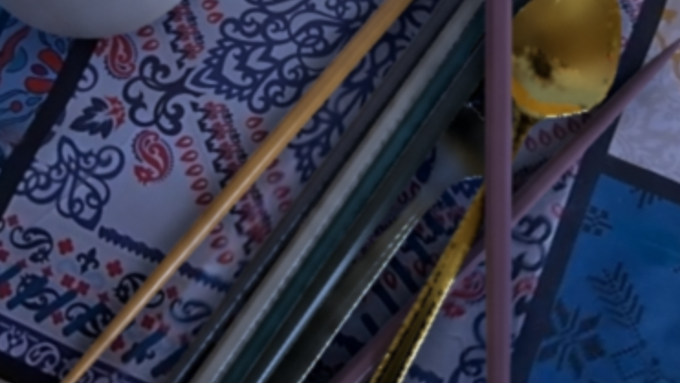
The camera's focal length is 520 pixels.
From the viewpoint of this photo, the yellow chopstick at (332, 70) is 177 mm away.
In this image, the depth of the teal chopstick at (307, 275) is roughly 160 mm.
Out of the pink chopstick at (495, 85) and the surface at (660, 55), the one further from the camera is the surface at (660, 55).
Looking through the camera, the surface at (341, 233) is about 163 mm away.
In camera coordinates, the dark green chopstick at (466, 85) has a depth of 169 mm.
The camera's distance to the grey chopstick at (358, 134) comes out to 172 mm.
